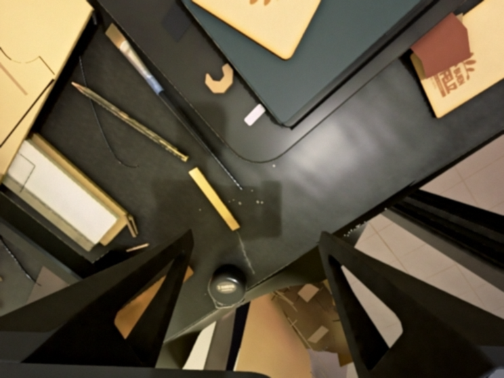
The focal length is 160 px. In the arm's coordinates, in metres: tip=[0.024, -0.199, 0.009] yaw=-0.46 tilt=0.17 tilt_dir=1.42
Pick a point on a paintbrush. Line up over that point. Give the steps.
Paintbrush: at (157, 87)
Going straight down, the gripper lands at: (259, 197)
Gap right in the picture: about -0.102 m
Gap up in the picture: about 0.113 m
Picture right, in the arm's axes = (cos(yaw), sin(yaw)) = (cos(-0.46), sin(-0.46)) = (0.896, -0.444)
Picture up, in the arm's axes = (-sin(yaw), cos(yaw)) = (0.444, 0.896)
Move = gap right * picture right + gap up * picture up = -0.102 * (0.896, -0.444) + 0.113 * (0.444, 0.896) = (-0.041, 0.147) m
Goal = tip + move = (0.024, -0.199) + (-0.041, 0.147) = (-0.017, -0.052) m
Distance to move = sqrt((-0.041)^2 + 0.147^2) = 0.153 m
Lined up to begin with (within 0.02 m)? 0.153 >= 0.02, so no
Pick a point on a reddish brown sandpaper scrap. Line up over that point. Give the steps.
Reddish brown sandpaper scrap: at (455, 37)
Going straight down, the gripper lands at: (259, 197)
Gap right in the picture: about 0.147 m
Gap up in the picture: about 0.140 m
Picture right, in the arm's axes = (cos(yaw), sin(yaw)) = (cos(-0.46), sin(-0.46)) = (0.896, -0.444)
Picture up, in the arm's axes = (-sin(yaw), cos(yaw)) = (0.444, 0.896)
Move = gap right * picture right + gap up * picture up = 0.147 * (0.896, -0.444) + 0.140 * (0.444, 0.896) = (0.194, 0.060) m
Goal = tip + move = (0.024, -0.199) + (0.194, 0.060) = (0.218, -0.139) m
Distance to move = sqrt(0.194^2 + 0.060^2) = 0.203 m
Lined up to begin with (within 0.02 m)? 0.203 >= 0.02, so no
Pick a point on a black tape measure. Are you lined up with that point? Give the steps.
Black tape measure: at (228, 284)
Going straight down, the gripper lands at: (259, 197)
Gap right in the picture: about -0.037 m
Gap up in the picture: about -0.109 m
Picture right, in the arm's axes = (cos(yaw), sin(yaw)) = (cos(-0.46), sin(-0.46)) = (0.896, -0.444)
Picture up, in the arm's axes = (-sin(yaw), cos(yaw)) = (0.444, 0.896)
Move = gap right * picture right + gap up * picture up = -0.037 * (0.896, -0.444) + (-0.109) * (0.444, 0.896) = (-0.082, -0.081) m
Goal = tip + move = (0.024, -0.199) + (-0.082, -0.081) = (-0.058, -0.280) m
Distance to move = sqrt((-0.082)^2 + (-0.081)^2) = 0.115 m
Lined up (within 0.02 m)? 0.115 >= 0.02, so no
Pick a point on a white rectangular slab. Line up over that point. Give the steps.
White rectangular slab: at (42, 195)
Going straight down, the gripper lands at: (259, 197)
Gap right in the picture: about -0.265 m
Gap up in the picture: about -0.002 m
Picture right, in the arm's axes = (cos(yaw), sin(yaw)) = (cos(-0.46), sin(-0.46)) = (0.896, -0.444)
Picture up, in the arm's axes = (-sin(yaw), cos(yaw)) = (0.444, 0.896)
Move = gap right * picture right + gap up * picture up = -0.265 * (0.896, -0.444) + (-0.002) * (0.444, 0.896) = (-0.238, 0.116) m
Goal = tip + move = (0.024, -0.199) + (-0.238, 0.116) = (-0.214, -0.083) m
Distance to move = sqrt((-0.238)^2 + 0.116^2) = 0.265 m
Lined up to begin with (within 0.02 m)? 0.265 >= 0.02, so no
